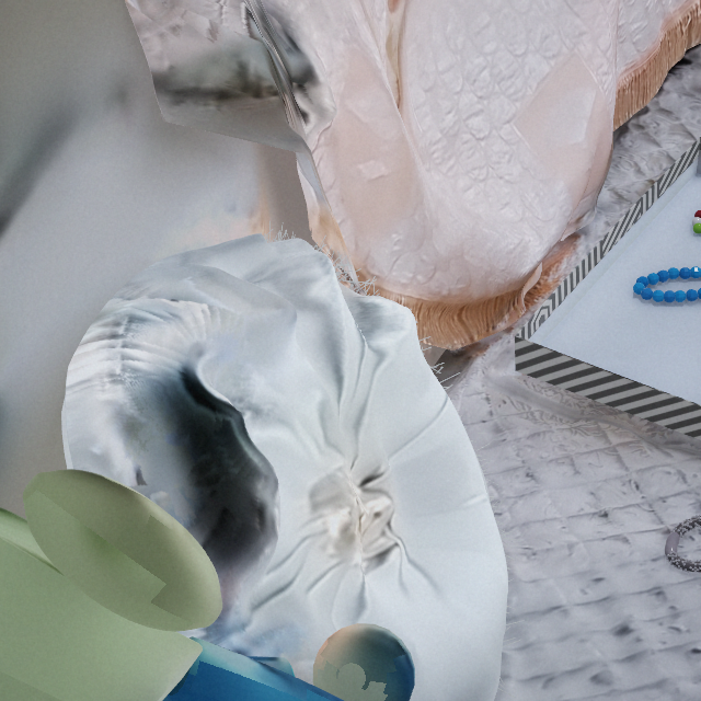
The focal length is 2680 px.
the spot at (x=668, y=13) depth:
2.45m.
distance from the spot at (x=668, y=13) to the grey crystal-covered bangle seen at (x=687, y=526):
0.60m.
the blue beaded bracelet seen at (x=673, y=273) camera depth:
2.29m.
